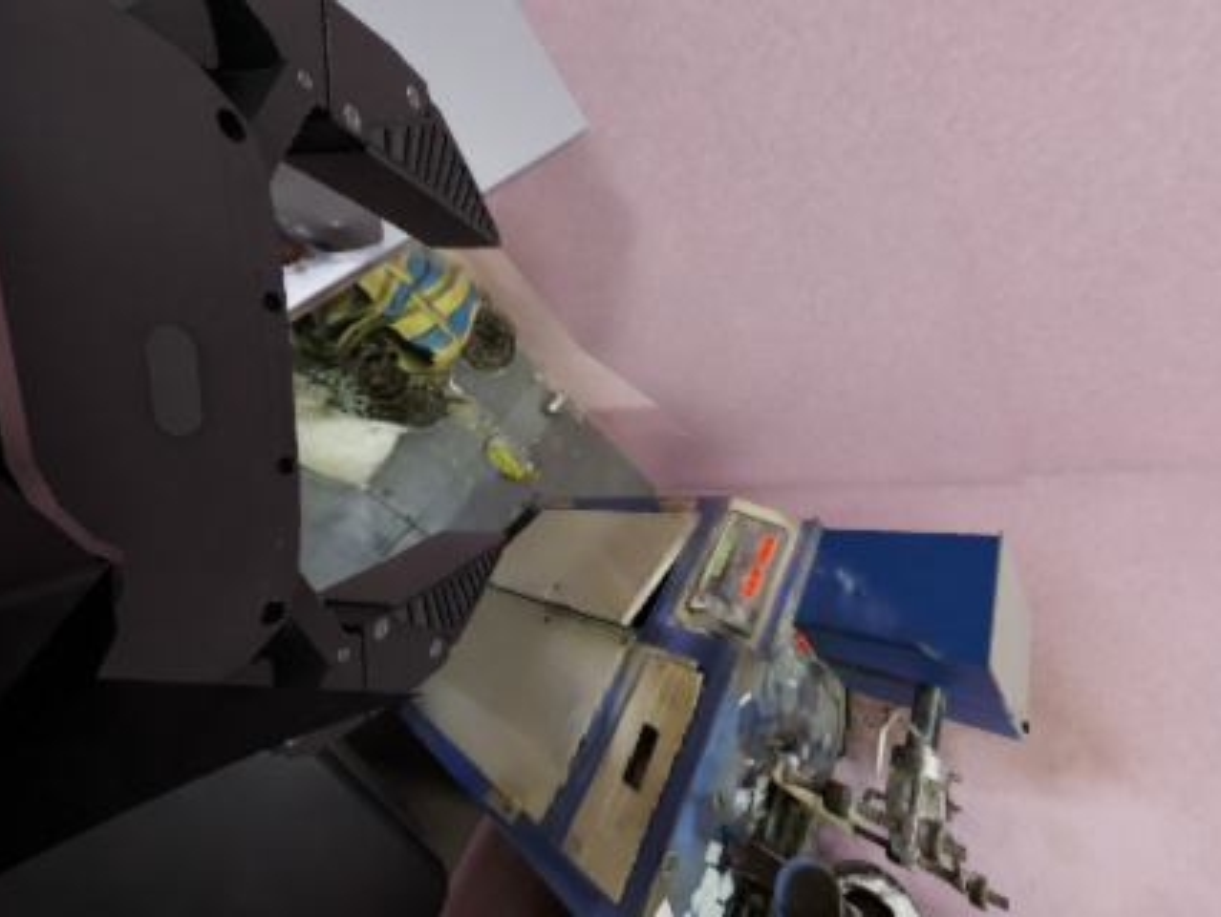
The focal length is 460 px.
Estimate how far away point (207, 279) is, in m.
0.059
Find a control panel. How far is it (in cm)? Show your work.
Position in the image: (740, 543)
Opposite edges: (705, 555), (779, 585)
Size in the image = sqrt((779 - 705)**2 + (585 - 555)**2) = 80 px
True size ~ 11.6 cm
Depth = focal length * true size / size in the image = 460 * 11.6 / 80 = 66.7 cm
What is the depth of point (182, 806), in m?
0.545
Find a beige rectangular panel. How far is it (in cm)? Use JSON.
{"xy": [603, 858], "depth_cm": 48.2}
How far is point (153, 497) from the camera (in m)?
0.054
